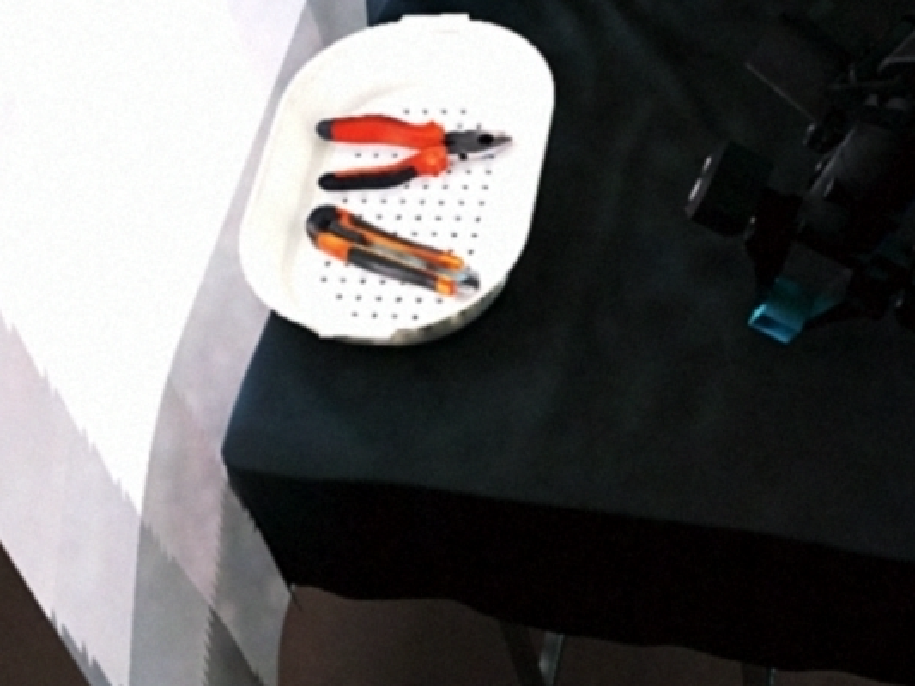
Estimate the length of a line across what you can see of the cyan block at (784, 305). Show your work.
Actual size ~ 3.9 cm
Edges: (770, 334), (796, 284)
Apparent size = sqrt((796 - 770)**2 + (334 - 284)**2) = 56 px
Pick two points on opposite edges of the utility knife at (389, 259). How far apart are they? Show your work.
Actual size ~ 3.4 cm
Edges: (383, 275), (399, 236)
Apparent size = sqrt((399 - 383)**2 + (275 - 236)**2) = 42 px
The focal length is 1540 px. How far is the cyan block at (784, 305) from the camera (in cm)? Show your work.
Distance = focal length * actual size / apparent size = 1540 * 3.9 / 56 = 107.2 cm
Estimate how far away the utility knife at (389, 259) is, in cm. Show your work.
Distance = focal length * actual size / apparent size = 1540 * 3.4 / 42 = 124.7 cm
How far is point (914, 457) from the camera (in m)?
1.032
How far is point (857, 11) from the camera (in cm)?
124.2
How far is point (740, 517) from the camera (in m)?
1.032
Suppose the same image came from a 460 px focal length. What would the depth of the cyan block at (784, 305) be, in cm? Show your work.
Distance = focal length * actual size / apparent size = 460 * 3.9 / 56 = 32.0 cm
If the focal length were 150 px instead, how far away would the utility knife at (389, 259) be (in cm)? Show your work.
Distance = focal length * actual size / apparent size = 150 * 3.4 / 42 = 12.1 cm
